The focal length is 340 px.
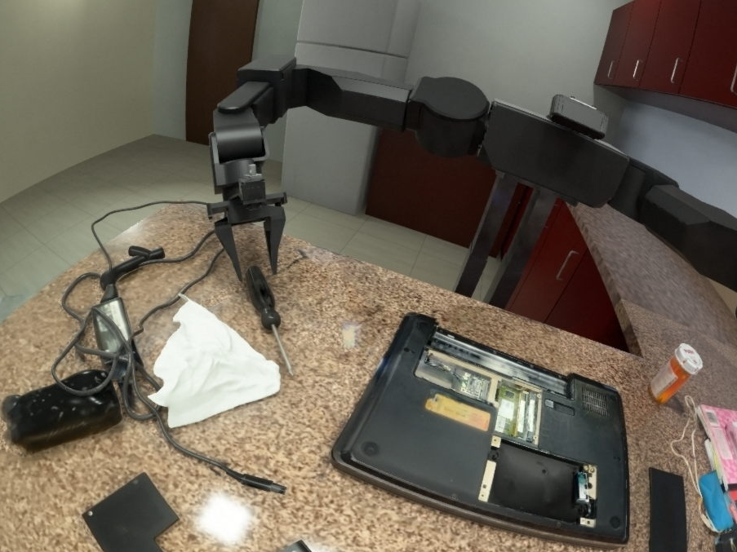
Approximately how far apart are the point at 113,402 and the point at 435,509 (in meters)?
0.32

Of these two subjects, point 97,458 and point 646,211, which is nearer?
point 97,458

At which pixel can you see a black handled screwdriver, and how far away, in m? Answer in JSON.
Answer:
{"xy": [259, 298], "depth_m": 0.424}

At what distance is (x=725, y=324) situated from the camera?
0.67 m

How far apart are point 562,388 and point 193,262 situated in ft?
1.88

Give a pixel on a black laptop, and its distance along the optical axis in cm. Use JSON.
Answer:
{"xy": [405, 450], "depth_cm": 29.3}

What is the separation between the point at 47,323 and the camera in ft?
1.08

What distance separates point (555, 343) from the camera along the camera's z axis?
49.2 cm

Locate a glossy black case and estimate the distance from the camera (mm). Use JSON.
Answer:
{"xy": [56, 412], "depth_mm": 213}

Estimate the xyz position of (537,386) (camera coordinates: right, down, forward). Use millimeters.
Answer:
(209, 138, 378)

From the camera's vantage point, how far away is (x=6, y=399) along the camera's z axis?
0.628ft

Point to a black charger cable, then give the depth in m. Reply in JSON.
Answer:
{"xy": [142, 400], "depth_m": 0.278}

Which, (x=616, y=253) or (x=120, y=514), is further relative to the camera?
(x=616, y=253)

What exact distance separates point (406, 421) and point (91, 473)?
12.75 inches

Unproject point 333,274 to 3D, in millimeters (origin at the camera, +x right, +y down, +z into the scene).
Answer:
(-55, -2, 536)

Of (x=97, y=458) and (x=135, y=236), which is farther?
(x=135, y=236)

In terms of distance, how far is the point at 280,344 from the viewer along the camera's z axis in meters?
0.39

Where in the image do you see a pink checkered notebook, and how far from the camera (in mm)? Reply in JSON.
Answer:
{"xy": [713, 421], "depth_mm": 350}

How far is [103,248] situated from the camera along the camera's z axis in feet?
1.39

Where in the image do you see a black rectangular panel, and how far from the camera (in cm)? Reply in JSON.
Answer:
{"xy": [667, 501], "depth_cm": 26.2}

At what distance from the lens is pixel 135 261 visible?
0.45 meters

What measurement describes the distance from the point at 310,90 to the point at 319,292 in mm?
423

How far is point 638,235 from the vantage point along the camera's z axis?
1069 mm
